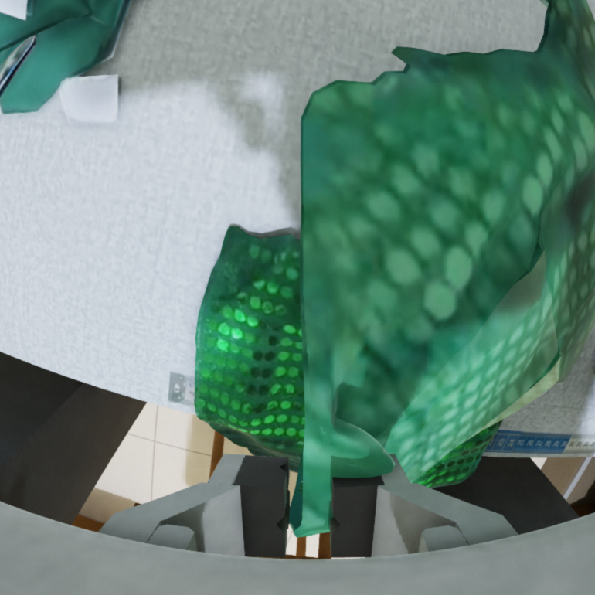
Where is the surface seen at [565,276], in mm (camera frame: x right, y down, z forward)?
(81, -5, 98)

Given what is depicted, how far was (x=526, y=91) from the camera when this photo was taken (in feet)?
0.23

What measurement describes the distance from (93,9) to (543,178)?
0.23 m

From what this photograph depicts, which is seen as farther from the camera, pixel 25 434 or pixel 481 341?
pixel 25 434

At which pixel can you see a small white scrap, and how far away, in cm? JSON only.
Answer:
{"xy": [96, 91], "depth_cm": 17.1}

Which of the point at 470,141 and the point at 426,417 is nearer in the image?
the point at 470,141

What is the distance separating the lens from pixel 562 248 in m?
0.09

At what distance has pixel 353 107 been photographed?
0.06 m

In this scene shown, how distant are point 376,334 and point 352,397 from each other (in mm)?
14

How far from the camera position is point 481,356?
0.08m

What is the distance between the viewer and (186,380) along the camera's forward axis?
0.22 metres

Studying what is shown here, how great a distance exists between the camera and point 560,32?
7.0 centimetres

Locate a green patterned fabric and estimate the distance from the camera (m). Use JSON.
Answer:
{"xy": [402, 234], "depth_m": 0.072}

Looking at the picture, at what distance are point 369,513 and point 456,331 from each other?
0.137 feet

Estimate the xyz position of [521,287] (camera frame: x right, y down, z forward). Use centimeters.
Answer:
(5.1, -0.2, 7.9)

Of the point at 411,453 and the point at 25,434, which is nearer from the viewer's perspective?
the point at 411,453

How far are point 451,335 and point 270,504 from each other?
0.05 meters

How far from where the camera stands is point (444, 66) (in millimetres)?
64

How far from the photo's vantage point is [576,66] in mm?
73
